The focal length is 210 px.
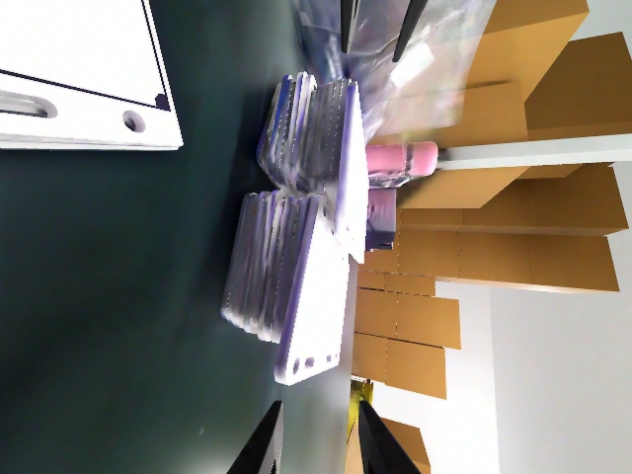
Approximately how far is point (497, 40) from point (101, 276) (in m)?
0.855

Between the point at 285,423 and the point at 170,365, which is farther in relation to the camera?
the point at 285,423

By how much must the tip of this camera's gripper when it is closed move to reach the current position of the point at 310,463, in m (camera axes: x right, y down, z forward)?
(-0.012, 0.358, 0.315)

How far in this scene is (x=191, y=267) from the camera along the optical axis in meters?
0.131

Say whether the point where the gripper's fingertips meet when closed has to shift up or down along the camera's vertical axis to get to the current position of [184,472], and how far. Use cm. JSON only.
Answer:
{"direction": "down", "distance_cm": 8.0}

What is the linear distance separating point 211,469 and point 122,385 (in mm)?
117

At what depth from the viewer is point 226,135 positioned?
0.509 feet

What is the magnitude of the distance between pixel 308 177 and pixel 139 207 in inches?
4.10

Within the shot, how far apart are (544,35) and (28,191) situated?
35.38 inches

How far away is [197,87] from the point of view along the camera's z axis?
13.0 cm

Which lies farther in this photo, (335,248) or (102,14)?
(335,248)

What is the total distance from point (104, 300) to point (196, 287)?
4.7 cm

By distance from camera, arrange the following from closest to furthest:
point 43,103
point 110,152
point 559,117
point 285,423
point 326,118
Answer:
point 43,103 < point 110,152 < point 326,118 < point 285,423 < point 559,117

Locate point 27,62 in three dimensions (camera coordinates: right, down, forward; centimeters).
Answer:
(-7.9, -4.8, 5.8)

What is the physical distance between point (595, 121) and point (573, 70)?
337mm

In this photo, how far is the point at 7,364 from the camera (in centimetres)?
6.7

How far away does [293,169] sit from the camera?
16.6 centimetres

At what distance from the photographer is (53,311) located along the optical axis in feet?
0.251

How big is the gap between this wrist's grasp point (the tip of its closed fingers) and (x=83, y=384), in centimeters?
9.6

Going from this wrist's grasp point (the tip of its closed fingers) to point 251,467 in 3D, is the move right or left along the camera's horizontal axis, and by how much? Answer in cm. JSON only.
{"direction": "left", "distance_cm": 1.7}

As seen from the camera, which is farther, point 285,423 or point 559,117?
point 559,117

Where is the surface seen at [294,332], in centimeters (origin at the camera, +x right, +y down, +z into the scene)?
(-1.0, 4.5, 9.9)

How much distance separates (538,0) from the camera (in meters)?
0.496

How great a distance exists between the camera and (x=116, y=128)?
0.077 metres

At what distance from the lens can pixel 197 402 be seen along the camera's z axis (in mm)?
140

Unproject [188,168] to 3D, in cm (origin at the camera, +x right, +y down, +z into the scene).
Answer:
(-7.7, -4.1, 12.6)

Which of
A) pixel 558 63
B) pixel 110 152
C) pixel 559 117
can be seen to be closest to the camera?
pixel 110 152
